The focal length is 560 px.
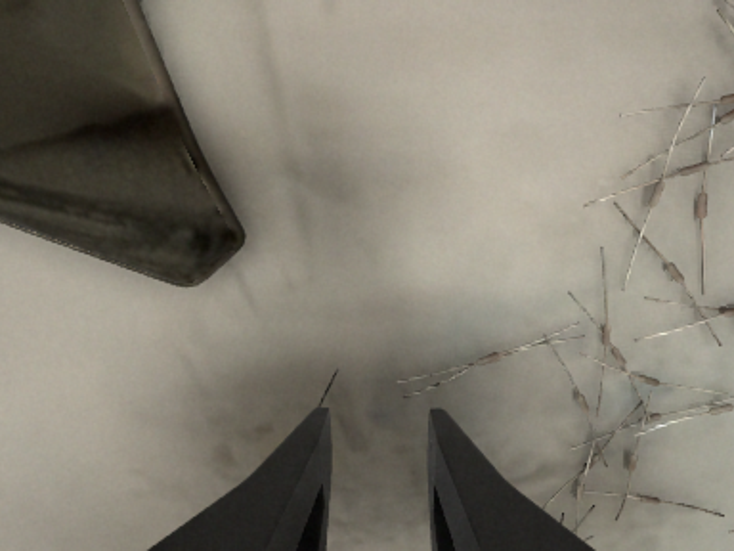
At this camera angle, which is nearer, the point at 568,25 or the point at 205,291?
the point at 568,25

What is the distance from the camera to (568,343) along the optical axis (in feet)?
0.55

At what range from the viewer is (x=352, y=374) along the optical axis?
0.566ft

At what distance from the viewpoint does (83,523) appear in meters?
0.20

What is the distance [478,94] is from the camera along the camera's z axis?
13.7cm

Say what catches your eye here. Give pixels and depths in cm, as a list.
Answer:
- straight resistor (696, 169): 13.8 cm

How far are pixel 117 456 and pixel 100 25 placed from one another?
0.14 metres

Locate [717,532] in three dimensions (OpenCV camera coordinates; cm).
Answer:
(12.6, 9.3, 19.8)

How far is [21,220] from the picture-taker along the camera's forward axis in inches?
5.57

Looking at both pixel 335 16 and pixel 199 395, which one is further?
pixel 199 395

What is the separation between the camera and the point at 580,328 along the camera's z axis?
164mm

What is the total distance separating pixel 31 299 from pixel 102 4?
88 millimetres

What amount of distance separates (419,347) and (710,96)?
0.330 ft

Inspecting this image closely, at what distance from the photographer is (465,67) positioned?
0.14m

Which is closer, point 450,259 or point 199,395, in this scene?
point 450,259

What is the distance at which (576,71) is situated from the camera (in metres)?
0.13

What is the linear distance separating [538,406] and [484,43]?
0.11 metres

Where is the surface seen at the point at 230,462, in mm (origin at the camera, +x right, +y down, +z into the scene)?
(-46, 63, 188)
